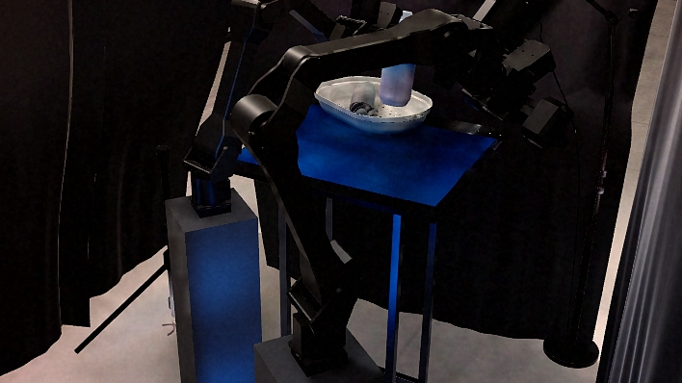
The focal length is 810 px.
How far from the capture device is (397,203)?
5.146ft

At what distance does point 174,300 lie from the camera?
1660 millimetres

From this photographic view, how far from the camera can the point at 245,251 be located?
1531mm

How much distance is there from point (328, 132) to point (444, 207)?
1.426 ft

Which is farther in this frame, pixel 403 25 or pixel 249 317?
pixel 249 317

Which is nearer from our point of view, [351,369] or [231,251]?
[351,369]

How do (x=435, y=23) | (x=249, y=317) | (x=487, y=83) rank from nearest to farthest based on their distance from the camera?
1. (x=435, y=23)
2. (x=487, y=83)
3. (x=249, y=317)

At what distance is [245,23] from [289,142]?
57.2cm

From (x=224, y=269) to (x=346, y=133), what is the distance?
511 mm

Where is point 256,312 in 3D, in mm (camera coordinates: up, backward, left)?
(-239, -1602, 167)

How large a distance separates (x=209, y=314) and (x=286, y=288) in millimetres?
376

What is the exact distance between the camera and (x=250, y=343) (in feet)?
5.338

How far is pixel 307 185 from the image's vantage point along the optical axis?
1.635 meters

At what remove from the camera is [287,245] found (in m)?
1.863

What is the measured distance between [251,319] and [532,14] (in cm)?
86.2

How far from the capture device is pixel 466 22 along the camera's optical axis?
1.019 m

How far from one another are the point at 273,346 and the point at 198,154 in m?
0.474

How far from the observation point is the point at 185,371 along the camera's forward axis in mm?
1696

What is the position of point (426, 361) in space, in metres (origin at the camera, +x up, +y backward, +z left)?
(-0.441, -2.100, -0.221)

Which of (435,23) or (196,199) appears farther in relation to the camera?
(196,199)

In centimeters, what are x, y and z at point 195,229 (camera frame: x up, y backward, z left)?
(-6.9, -146.8, 26.4)

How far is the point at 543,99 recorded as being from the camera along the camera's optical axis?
3.441 feet

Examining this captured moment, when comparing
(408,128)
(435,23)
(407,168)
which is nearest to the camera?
(435,23)
